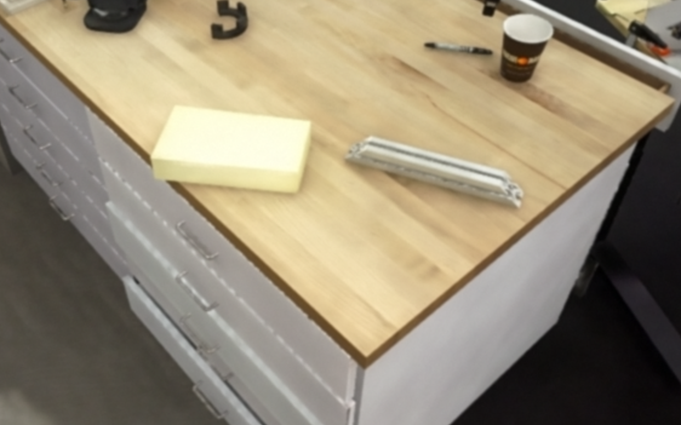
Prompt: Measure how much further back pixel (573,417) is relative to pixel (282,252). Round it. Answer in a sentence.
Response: Depth difference is 81 cm.

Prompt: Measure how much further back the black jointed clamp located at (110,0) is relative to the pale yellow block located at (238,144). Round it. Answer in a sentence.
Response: Depth difference is 26 cm.

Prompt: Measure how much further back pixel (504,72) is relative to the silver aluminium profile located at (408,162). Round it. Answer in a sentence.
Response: Depth difference is 20 cm.

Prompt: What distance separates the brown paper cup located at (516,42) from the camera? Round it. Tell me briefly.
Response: 141 cm or so.

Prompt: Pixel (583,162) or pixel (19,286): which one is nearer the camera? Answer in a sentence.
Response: The nearer one is pixel (583,162).

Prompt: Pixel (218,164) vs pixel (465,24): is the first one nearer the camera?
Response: yes

